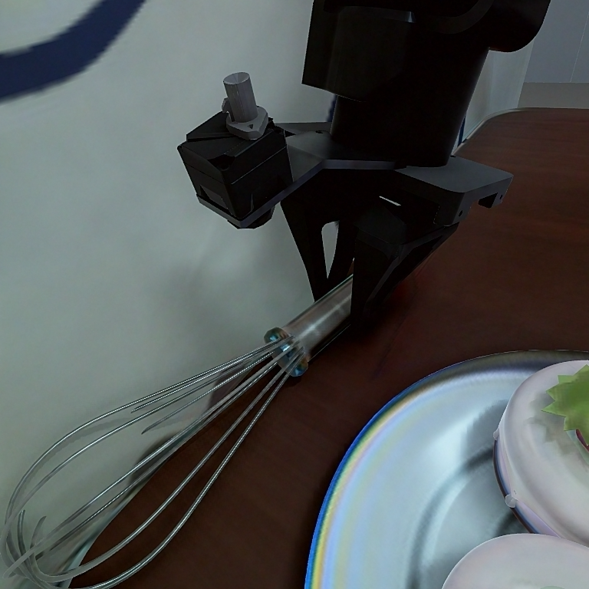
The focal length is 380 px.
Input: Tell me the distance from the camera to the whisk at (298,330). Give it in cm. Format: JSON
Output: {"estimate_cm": 20.9}
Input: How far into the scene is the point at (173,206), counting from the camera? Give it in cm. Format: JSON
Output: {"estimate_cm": 17.0}
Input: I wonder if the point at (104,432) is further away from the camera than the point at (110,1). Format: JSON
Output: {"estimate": true}
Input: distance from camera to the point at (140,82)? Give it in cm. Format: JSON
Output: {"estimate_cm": 14.9}
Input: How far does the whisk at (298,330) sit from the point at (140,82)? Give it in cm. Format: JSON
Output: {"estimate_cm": 13.3}
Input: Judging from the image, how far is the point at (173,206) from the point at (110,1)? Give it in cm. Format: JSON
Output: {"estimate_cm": 7.4}
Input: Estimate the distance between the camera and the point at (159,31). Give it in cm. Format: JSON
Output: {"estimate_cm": 15.3}
